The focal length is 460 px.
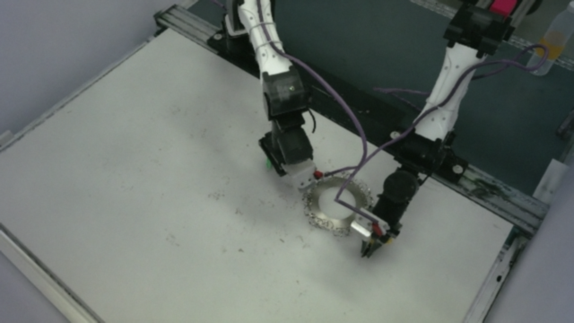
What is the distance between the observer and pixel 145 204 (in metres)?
1.076

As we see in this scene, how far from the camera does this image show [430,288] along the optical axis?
3.149 feet

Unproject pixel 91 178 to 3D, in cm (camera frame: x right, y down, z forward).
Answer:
(-47.5, 4.0, 111.7)

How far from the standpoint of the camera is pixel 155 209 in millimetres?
1068

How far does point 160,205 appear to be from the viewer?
3.526ft

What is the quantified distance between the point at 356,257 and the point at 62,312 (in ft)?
2.060

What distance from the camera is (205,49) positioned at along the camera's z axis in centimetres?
135.9

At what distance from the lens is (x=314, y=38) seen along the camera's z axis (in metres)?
1.379

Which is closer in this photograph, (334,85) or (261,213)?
(261,213)

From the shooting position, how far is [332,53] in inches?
52.86

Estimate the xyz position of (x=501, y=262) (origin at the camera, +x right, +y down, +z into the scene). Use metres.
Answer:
(0.483, 0.227, 1.033)

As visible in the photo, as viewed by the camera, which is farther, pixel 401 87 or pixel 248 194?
pixel 401 87

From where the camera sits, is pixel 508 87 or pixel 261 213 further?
pixel 508 87

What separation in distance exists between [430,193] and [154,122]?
720 mm

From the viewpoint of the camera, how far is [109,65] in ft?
4.565

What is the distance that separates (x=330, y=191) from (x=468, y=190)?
330 millimetres

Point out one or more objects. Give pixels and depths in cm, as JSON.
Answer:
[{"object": "keyring", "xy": [316, 194], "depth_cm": 108.2}]

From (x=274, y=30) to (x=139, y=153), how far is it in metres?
0.500
